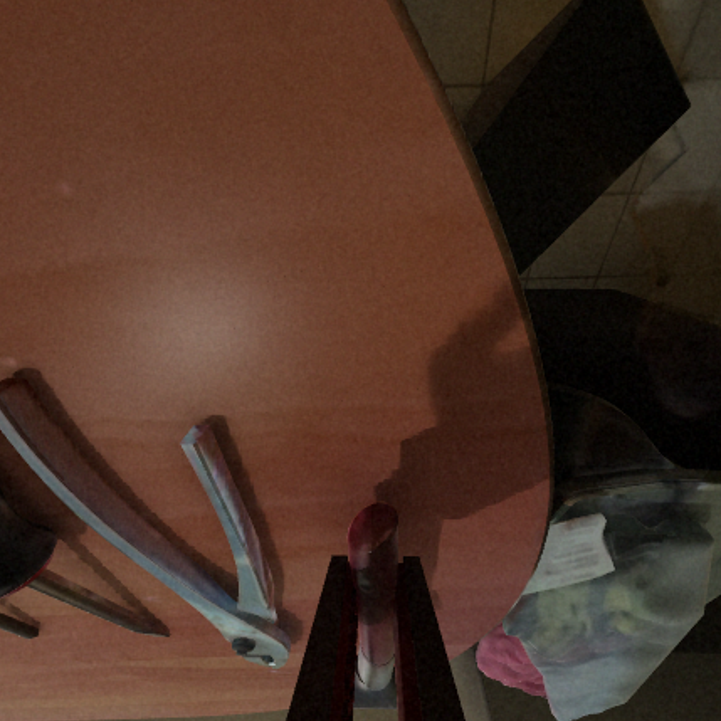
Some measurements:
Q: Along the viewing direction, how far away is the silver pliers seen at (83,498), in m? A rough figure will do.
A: The camera is 0.09 m from the silver pliers seen at (83,498).
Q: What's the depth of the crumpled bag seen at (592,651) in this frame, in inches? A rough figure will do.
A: Its depth is about 7 in.
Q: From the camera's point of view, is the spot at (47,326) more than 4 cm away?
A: Yes
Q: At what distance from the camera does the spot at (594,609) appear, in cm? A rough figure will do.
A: 16 cm, roughly.
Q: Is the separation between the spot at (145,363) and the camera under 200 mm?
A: Yes
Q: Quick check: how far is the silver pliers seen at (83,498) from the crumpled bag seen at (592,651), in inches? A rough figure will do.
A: My estimate is 12 in.
